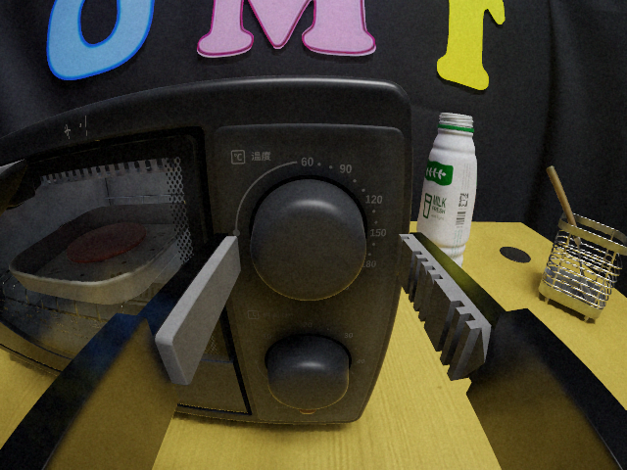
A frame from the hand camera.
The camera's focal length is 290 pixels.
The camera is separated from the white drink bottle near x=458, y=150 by 247 mm.
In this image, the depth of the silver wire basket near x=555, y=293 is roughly 251 mm.
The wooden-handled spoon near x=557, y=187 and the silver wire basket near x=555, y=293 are 133 mm apart.
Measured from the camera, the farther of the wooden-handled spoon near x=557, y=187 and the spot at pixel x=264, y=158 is the wooden-handled spoon near x=557, y=187.
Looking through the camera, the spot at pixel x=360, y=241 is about 77 mm away.
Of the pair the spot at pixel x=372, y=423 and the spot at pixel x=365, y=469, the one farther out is the spot at pixel x=372, y=423.
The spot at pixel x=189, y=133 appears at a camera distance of 87 mm.
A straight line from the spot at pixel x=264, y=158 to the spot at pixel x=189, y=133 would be 30 mm long.
